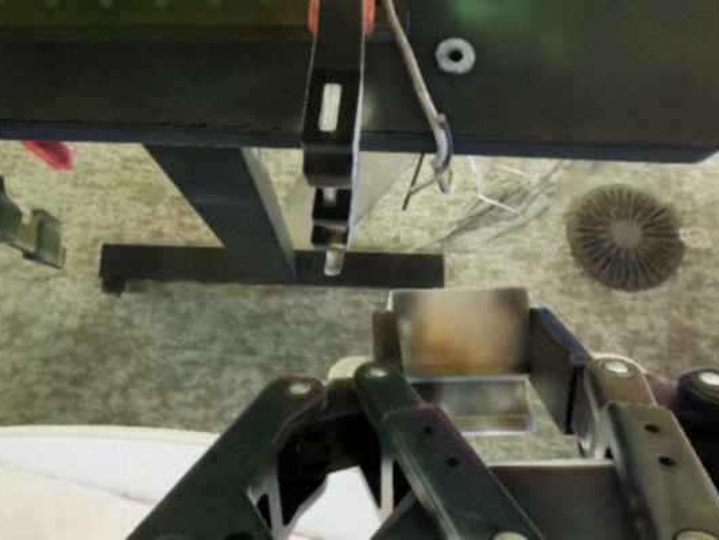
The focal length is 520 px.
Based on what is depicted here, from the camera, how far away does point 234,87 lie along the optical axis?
0.25 metres

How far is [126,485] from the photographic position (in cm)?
23.0

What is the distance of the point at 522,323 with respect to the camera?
0.16 metres

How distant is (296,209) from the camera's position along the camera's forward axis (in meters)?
1.01

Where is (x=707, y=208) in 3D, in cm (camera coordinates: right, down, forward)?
(67.7, -11.9, 103.6)

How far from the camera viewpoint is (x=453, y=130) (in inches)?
9.85

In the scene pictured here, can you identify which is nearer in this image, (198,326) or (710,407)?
(710,407)

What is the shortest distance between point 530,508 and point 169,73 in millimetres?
246

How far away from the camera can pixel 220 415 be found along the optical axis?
919mm

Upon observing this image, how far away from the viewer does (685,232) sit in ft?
3.36

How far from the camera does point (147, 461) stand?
23.3cm

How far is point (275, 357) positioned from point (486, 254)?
43.8cm

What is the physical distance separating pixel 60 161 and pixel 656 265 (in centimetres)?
99.9

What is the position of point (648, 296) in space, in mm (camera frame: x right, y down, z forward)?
(540, 49, 994)

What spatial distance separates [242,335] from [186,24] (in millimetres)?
756

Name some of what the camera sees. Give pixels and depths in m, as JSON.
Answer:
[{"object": "cord", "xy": [428, 110], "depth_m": 0.229}, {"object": "washer", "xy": [462, 66], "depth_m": 0.255}]

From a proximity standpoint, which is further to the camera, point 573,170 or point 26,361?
point 573,170

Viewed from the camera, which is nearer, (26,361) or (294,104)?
(294,104)
